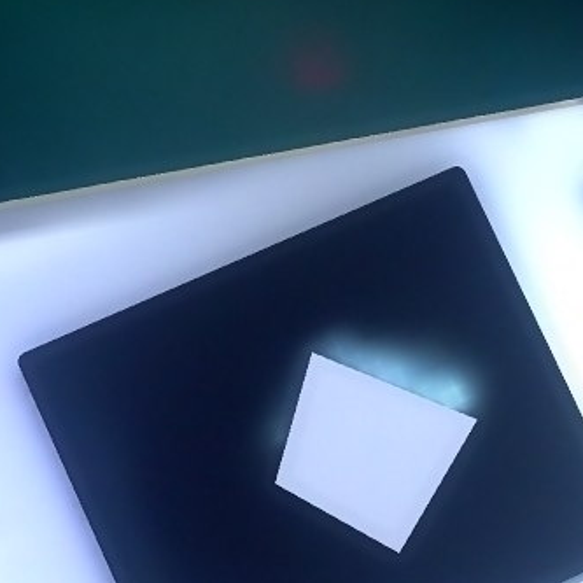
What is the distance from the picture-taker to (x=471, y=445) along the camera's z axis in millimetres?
273

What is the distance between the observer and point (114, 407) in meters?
0.276

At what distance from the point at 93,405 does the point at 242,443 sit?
0.103 feet

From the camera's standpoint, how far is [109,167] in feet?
2.477

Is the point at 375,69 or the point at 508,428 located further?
the point at 375,69

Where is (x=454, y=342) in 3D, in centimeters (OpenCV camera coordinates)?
(3.4, 1.1, 27.8)

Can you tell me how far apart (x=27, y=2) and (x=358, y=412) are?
558 mm

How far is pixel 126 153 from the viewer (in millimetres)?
757

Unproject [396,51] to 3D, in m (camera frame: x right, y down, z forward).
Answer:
(0.061, -0.136, 0.769)

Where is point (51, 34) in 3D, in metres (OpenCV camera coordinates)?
(-0.133, -0.142, 0.772)

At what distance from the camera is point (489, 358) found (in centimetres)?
27.7

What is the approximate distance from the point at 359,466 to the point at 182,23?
1.769 ft

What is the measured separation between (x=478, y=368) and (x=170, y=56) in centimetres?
52.4

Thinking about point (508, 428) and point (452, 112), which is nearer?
point (508, 428)

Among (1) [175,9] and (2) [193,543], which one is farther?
(1) [175,9]

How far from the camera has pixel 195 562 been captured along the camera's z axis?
269mm

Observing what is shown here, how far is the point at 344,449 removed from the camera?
0.896 feet

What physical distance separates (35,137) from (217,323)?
19.83 inches

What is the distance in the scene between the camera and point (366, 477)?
0.272 m

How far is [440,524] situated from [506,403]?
29 millimetres

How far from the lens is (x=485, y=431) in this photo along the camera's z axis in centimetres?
27.4
